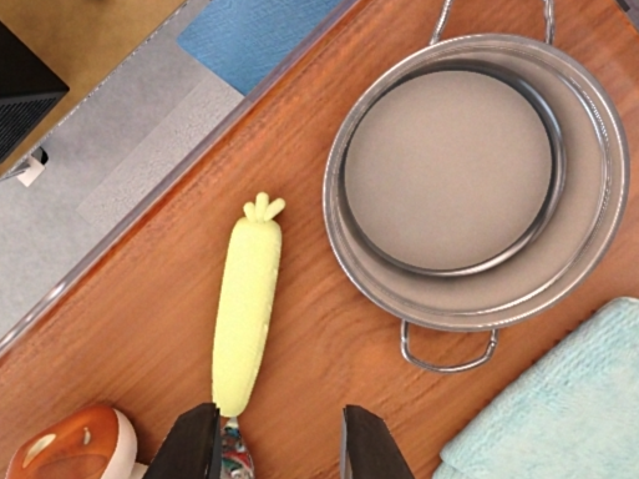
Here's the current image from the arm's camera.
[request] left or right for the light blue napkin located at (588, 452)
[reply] Right.
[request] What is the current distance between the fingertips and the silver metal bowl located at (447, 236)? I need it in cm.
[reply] 10 centimeters.
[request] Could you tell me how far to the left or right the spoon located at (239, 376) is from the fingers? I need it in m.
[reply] Left 0.02 meters.
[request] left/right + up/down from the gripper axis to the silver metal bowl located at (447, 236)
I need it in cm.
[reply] Right 6 centimeters, then up 4 centimeters.
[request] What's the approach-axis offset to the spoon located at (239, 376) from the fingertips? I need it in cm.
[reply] 5 centimeters.
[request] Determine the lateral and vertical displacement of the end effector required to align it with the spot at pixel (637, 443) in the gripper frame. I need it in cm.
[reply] Right 15 centimeters, then down 5 centimeters.
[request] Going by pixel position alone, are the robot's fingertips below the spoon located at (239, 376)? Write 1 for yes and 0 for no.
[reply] 1.
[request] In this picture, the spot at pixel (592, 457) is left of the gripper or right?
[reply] Right.
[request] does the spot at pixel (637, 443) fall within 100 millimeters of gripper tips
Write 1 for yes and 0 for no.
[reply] 0
